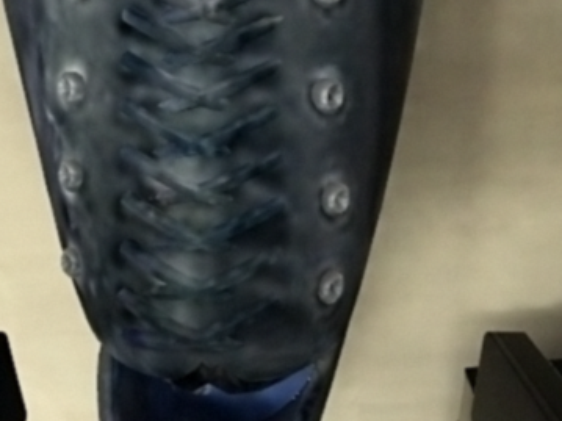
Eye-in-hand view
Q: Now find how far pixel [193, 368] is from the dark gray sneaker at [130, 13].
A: 5.4cm
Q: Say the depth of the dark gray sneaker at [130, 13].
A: Somewhere near 7.4cm.
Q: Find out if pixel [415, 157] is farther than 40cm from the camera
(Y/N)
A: N
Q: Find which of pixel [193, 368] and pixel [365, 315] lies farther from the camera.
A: Pixel [365, 315] is deeper.
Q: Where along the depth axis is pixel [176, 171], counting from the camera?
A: Around 7.3cm.
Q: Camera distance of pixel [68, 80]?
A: About 7.8cm from the camera.
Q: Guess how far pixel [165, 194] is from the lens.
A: Its depth is about 7.3cm.
